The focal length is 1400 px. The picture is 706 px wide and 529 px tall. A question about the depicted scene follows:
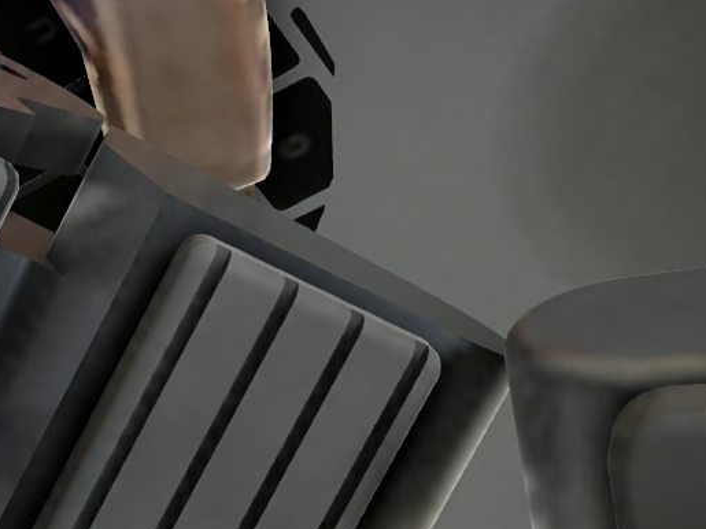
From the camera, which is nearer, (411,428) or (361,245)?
(411,428)

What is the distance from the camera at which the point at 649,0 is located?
0.595ft

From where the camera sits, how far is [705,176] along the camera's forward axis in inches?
7.79

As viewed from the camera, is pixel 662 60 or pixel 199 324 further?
pixel 662 60

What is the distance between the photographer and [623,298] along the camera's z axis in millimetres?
74

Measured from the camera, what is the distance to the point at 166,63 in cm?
17.1

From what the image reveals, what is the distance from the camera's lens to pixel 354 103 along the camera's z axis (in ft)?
0.624

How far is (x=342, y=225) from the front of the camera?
0.202 meters

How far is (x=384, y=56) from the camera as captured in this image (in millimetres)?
186

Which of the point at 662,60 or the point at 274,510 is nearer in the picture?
the point at 274,510

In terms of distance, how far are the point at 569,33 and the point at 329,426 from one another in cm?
12.3

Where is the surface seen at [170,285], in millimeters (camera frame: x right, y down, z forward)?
(-9, 1, 68)

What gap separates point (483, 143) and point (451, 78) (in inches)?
0.44

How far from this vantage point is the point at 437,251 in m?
0.205

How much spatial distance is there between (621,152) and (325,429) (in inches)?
5.20

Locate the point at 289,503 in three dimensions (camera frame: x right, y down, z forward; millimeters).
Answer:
(-3, 12, 72)

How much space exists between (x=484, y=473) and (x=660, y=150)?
66 millimetres

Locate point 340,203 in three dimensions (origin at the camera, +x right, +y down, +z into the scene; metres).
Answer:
(-0.002, -0.009, 0.200)

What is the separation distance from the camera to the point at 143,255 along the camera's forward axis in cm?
6.9

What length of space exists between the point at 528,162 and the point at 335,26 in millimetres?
34
